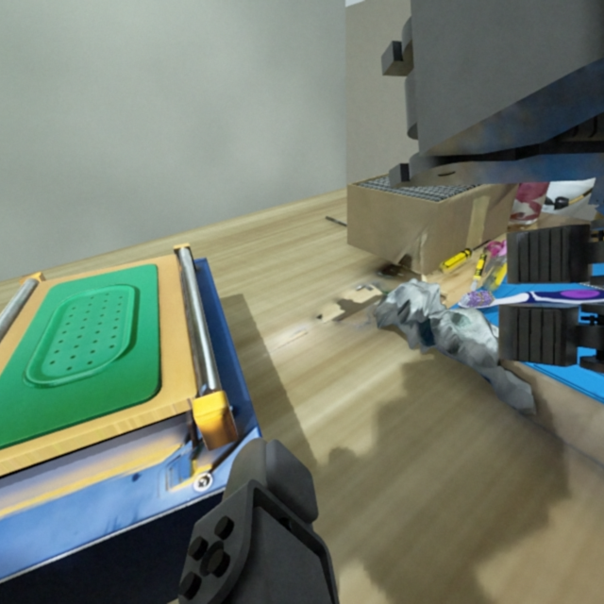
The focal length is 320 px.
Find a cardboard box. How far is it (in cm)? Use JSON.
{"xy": [470, 215], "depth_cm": 47.3}
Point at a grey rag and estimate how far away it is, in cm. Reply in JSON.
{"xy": [477, 333], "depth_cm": 31.0}
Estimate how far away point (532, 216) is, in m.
0.59
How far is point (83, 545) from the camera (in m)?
0.13
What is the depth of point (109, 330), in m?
0.20
